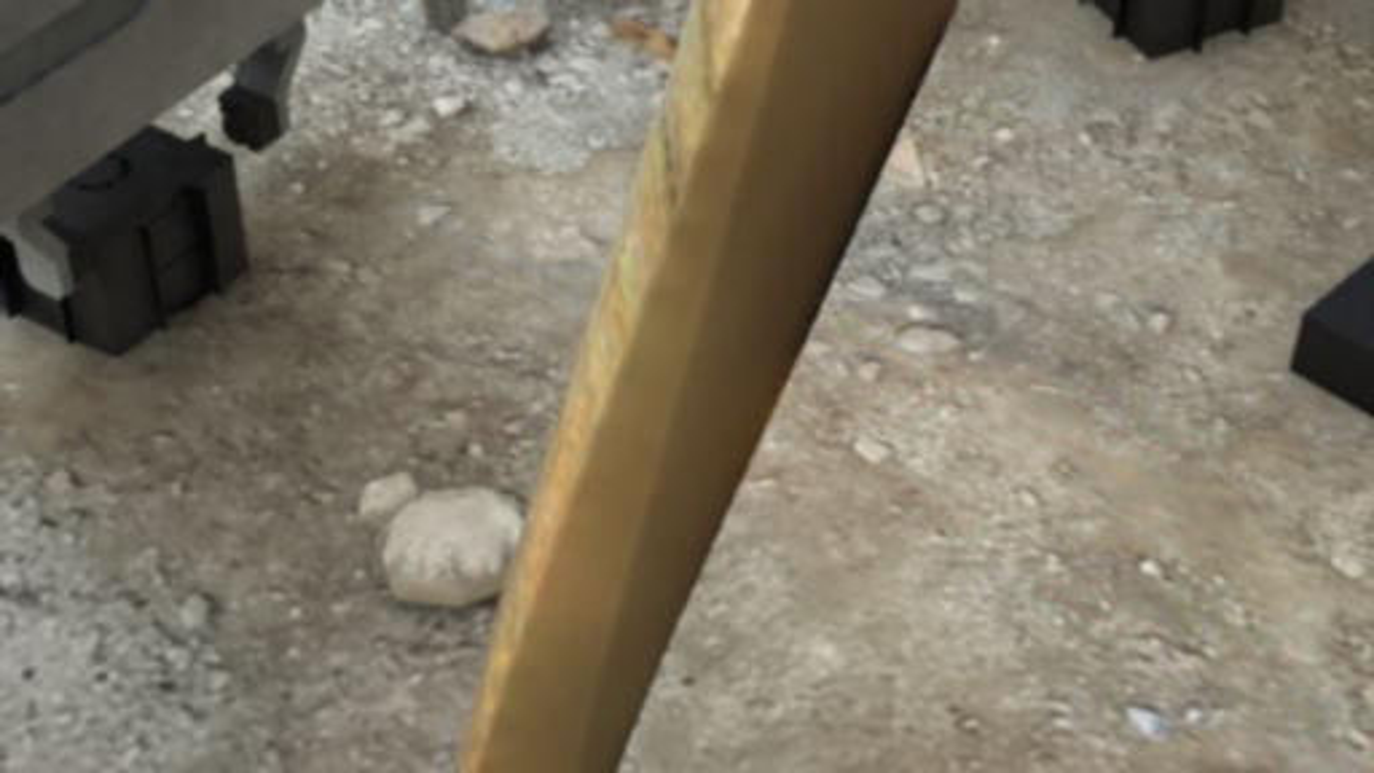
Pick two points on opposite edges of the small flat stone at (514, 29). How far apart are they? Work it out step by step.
Real size ~ 3.9 cm
Opposite edges: (453, 38), (552, 25)
Size in pixels = sqrt((552 - 453)**2 + (38 - 25)**2) = 100 px
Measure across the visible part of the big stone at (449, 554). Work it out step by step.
Real size ~ 3.4 cm
Opposite edges: (445, 491), (454, 606)
Size in pixels = sqrt((454 - 445)**2 + (606 - 491)**2) = 115 px
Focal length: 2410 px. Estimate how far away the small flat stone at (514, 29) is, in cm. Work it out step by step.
Distance from the camera = focal length * real size / size in pixels = 2410 * 3.9 / 100 = 94.0 cm
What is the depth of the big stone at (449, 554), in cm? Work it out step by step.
Distance from the camera = focal length * real size / size in pixels = 2410 * 3.4 / 115 = 71.3 cm
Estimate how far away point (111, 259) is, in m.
0.76
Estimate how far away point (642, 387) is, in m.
0.39
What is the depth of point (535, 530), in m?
0.44
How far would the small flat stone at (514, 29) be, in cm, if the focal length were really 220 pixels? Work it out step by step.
Distance from the camera = focal length * real size / size in pixels = 220 * 3.9 / 100 = 8.6 cm
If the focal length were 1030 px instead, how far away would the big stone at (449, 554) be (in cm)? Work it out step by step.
Distance from the camera = focal length * real size / size in pixels = 1030 * 3.4 / 115 = 30.5 cm
